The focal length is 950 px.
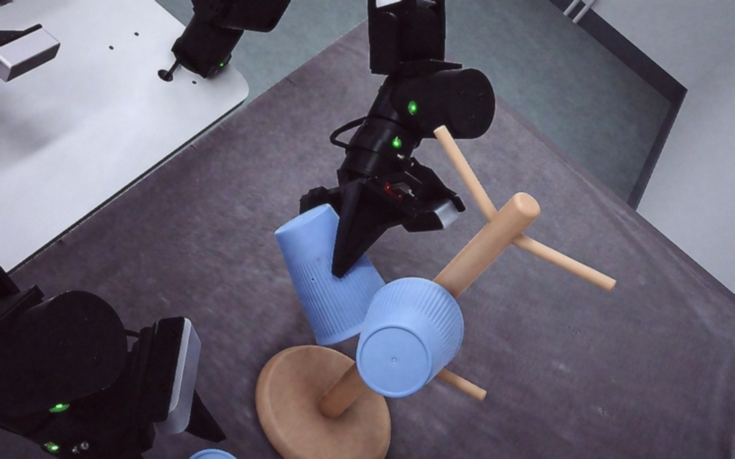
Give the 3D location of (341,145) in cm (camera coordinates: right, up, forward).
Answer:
(-2.4, 7.7, 86.8)

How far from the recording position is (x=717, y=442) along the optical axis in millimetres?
1225

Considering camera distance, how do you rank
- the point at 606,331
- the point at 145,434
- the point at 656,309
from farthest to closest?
1. the point at 656,309
2. the point at 606,331
3. the point at 145,434

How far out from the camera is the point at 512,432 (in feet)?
3.427

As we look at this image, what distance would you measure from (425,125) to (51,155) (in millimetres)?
386

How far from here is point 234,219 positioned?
1.029 m

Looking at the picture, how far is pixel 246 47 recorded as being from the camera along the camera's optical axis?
253.0 cm

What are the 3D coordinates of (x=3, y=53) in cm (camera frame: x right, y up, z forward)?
(-32.5, 15.8, 84.9)

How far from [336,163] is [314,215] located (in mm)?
363

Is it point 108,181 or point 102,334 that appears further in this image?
point 108,181

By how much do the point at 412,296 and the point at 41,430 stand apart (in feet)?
0.932

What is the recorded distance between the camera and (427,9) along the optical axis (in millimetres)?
888

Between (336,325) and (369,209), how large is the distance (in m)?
0.105

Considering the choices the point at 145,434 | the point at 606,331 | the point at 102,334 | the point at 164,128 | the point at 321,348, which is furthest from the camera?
the point at 606,331

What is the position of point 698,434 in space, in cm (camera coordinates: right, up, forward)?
(42.3, -26.3, 121.4)

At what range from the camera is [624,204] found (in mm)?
1485

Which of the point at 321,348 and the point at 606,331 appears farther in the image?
the point at 606,331

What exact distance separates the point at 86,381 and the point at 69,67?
1.938 feet

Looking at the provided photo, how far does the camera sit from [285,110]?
119.4 centimetres

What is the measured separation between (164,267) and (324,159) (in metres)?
0.304

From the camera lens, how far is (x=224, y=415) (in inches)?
34.14

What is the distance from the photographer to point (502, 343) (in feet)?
3.703
